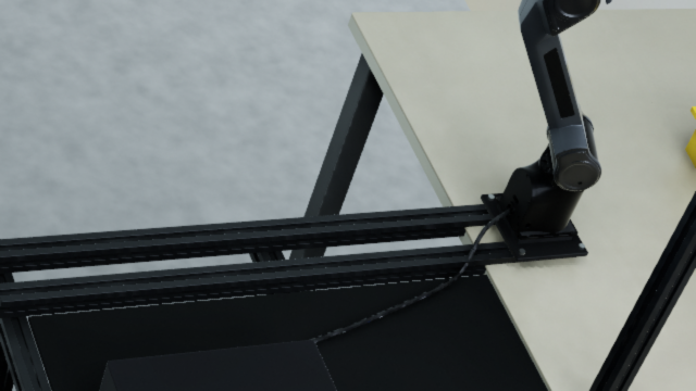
What's the camera's distance to pixel (489, 281)?

8.4 ft

Tell me how far into the scene pixel (356, 279) sits, measured from the camera.

8.1 ft

What's the distance from my viewpoint to pixel (637, 292)?

8.5 ft

Distance from camera to pixel (7, 248): does it exceed 16 ft? Return a boolean.

false

Is pixel (533, 209) in excess of 14 ft from the lens? Return a boolean.

false

Guess how far pixel (235, 300) is from the lens.

7.9 ft

